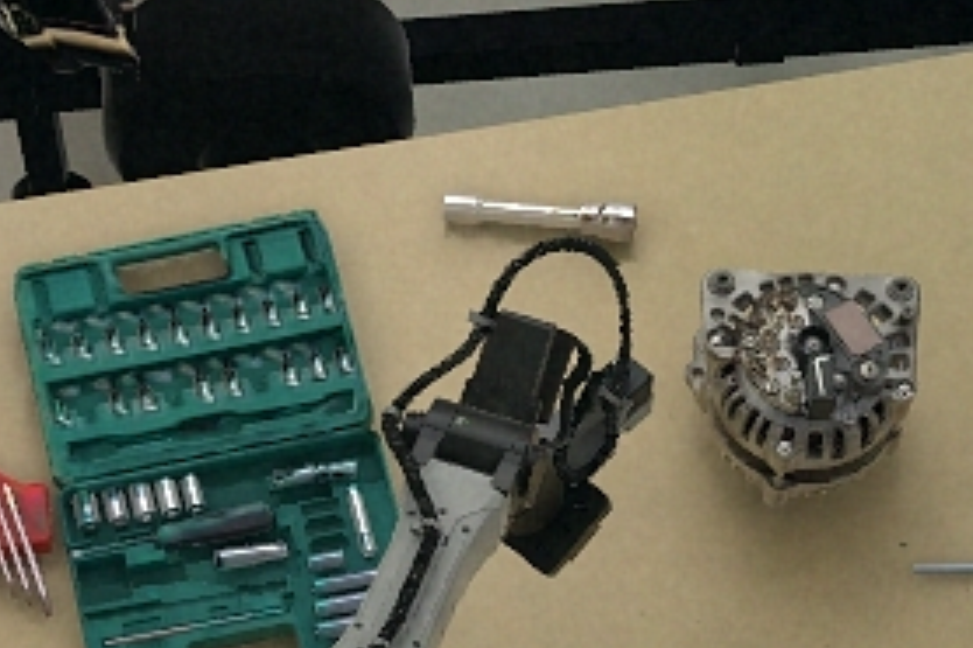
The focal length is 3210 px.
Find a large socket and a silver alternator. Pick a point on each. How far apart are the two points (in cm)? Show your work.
Large socket: pixel (617, 222), depth ~ 248.8 cm
Silver alternator: pixel (778, 425), depth ~ 227.7 cm
Gap across the image ~ 18.3 cm
Depth gap = 248.8 - 227.7 = 21.1 cm
Total distance = sqrt(gap across the image**2 + depth gap**2) = sqrt(18.3**2 + 21.1**2) = 27.9 cm
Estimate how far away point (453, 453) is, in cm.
195.8
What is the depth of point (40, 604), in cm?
239.9
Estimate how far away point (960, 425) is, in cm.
241.1
